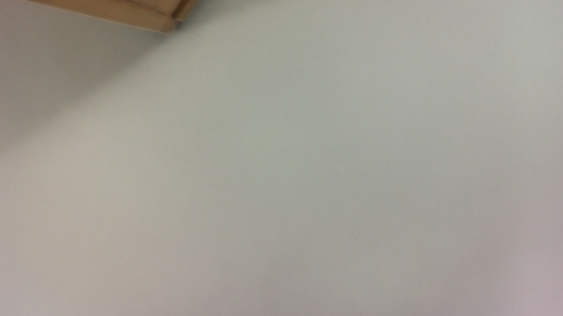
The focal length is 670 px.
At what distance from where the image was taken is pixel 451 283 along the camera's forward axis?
0.370 m

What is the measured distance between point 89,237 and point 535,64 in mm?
278

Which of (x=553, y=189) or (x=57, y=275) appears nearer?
(x=553, y=189)

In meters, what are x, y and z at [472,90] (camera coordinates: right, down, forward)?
(0.102, -0.036, 0.358)

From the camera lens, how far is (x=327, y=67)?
0.373 m

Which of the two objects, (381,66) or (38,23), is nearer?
(381,66)

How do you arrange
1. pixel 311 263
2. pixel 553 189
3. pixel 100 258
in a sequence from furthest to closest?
pixel 100 258 → pixel 311 263 → pixel 553 189

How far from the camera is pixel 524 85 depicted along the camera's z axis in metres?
0.352

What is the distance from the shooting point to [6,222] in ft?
1.394

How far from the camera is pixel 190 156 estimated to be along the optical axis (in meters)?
0.395

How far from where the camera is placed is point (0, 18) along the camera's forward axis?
16.22 inches

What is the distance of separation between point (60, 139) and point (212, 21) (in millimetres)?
121

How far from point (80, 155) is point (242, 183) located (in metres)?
0.104

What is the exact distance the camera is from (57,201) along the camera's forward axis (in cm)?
41.6

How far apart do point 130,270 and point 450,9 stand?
24.2 cm

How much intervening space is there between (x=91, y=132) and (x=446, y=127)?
0.691 ft

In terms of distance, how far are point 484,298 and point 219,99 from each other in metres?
0.185

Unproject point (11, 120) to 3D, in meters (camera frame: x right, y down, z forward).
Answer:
(-0.170, -0.024, 0.417)

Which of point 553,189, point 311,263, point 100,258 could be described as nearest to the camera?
point 553,189

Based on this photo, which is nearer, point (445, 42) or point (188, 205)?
point (445, 42)

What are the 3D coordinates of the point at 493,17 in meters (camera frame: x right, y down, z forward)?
(0.112, -0.074, 0.352)

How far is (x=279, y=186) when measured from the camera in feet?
1.263

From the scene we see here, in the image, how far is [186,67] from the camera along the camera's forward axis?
39.0 centimetres
